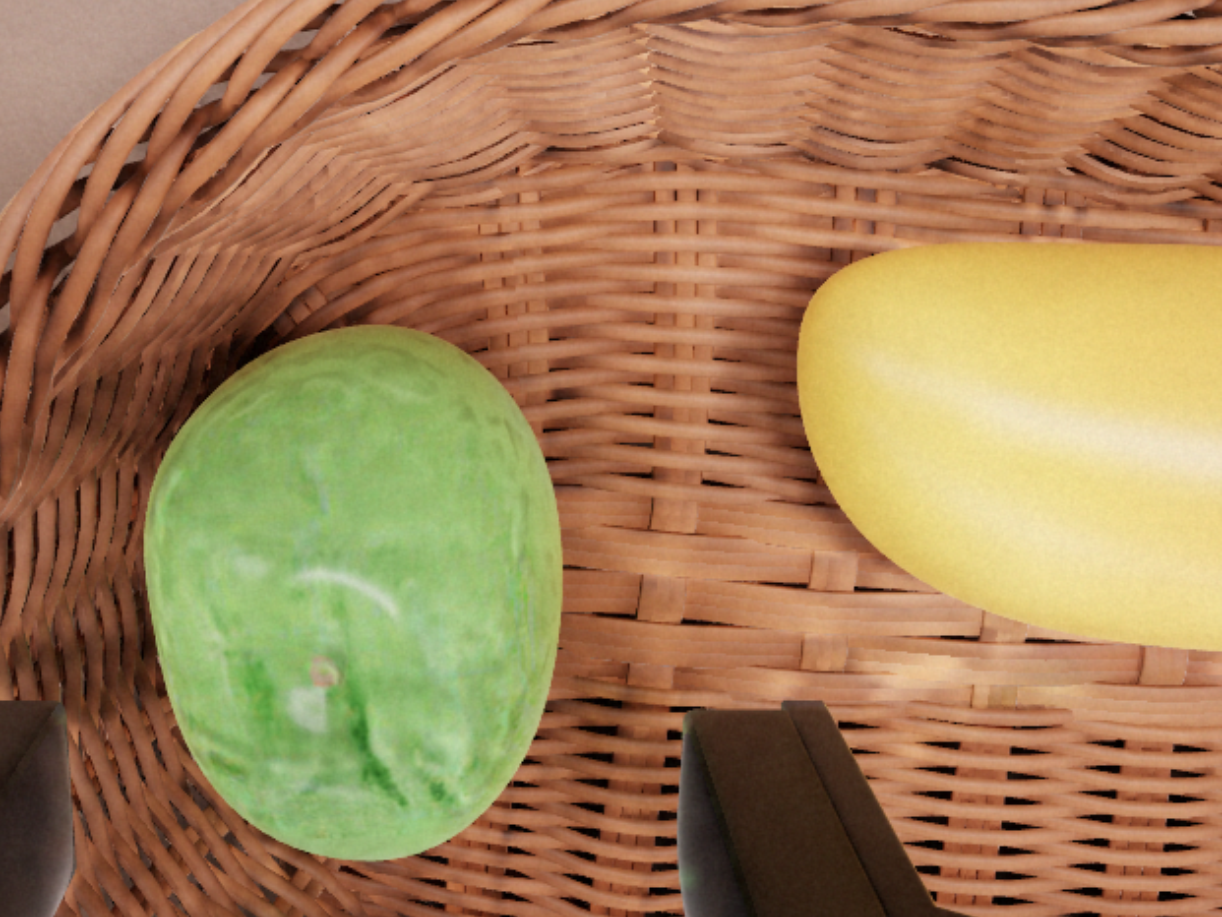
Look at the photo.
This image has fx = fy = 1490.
[request] Along the viewing direction, how far away is the green fruit @ (349,524), in centimetres?
[reply] 20 centimetres
[request] What's the actual width across the green fruit @ (349,524), in centimetres?
[reply] 6 centimetres
